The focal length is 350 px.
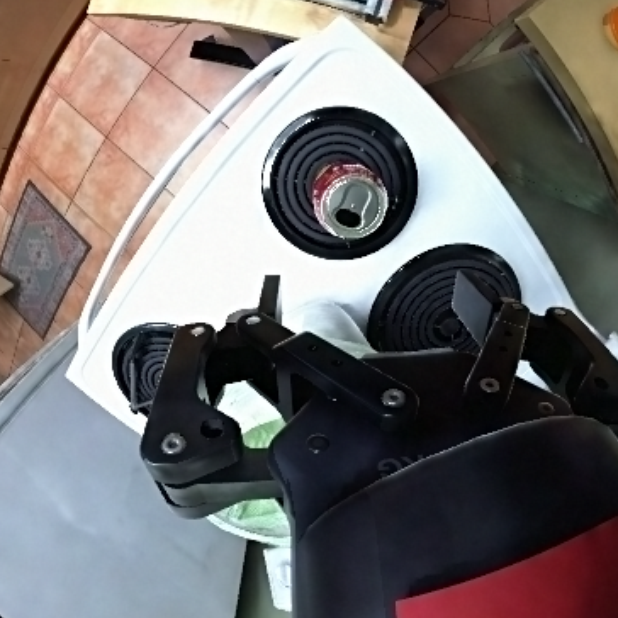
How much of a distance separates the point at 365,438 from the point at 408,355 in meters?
0.035

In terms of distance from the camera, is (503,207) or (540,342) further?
(503,207)

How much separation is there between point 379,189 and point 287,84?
0.613ft

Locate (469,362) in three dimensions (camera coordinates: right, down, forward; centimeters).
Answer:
(4.8, 1.7, 9.6)

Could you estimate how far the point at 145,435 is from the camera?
70 mm

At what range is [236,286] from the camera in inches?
18.11

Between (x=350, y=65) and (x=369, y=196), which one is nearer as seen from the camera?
(x=369, y=196)

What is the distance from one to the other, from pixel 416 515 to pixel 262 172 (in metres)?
0.402

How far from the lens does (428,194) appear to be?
0.396 m

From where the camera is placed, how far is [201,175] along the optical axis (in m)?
0.386

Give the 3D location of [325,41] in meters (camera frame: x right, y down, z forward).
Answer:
(0.021, -0.299, 0.308)

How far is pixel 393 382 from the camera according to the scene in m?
0.080

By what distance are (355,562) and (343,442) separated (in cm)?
3.5

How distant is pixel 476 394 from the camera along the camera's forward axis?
74 mm

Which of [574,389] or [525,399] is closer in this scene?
[525,399]

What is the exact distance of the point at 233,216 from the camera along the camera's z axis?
0.415 m

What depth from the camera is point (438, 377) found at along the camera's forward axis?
0.297 ft
